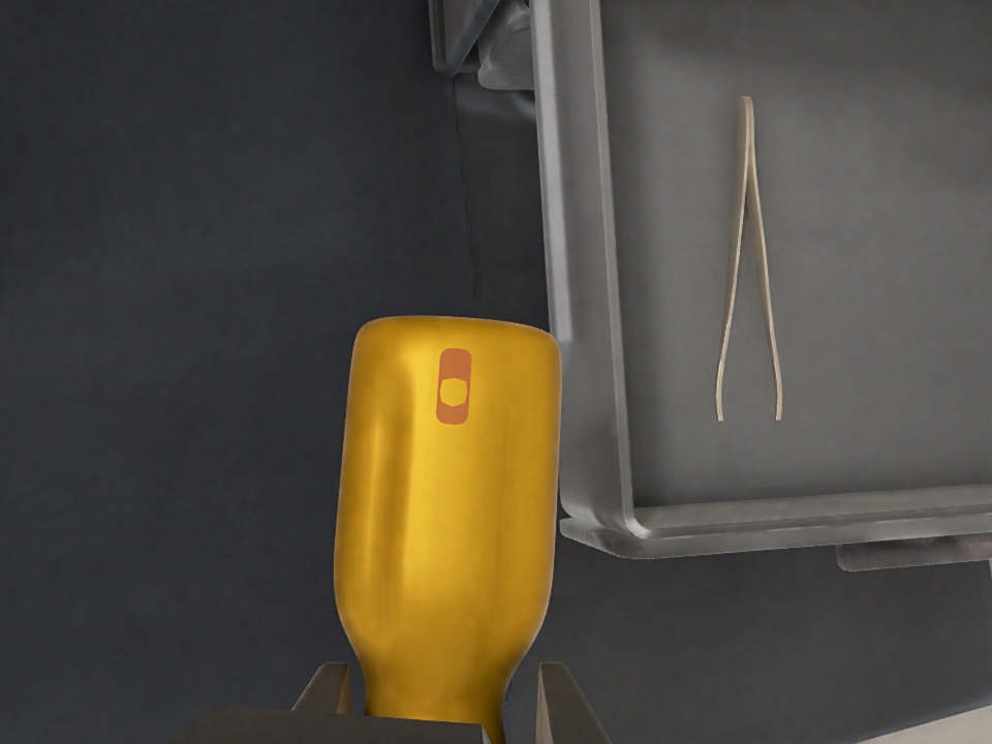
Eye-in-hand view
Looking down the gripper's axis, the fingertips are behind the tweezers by 4.4 inches.
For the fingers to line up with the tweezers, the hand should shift 2.3 inches to the right.
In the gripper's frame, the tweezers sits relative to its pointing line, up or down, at 1.2 inches up.
